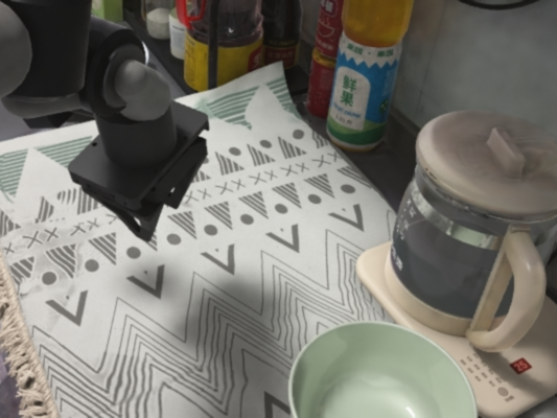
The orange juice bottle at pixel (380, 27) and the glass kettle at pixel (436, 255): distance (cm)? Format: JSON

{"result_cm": 29.7}

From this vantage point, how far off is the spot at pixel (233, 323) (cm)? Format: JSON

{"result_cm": 67.3}

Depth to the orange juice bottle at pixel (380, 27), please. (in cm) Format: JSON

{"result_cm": 78.1}

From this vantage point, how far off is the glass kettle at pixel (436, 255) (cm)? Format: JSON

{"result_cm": 61.3}

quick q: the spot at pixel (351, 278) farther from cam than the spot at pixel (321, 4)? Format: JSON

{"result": false}

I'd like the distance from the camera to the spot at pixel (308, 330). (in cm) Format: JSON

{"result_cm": 67.5}

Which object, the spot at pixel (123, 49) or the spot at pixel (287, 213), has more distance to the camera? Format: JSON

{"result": "spot at pixel (287, 213)"}

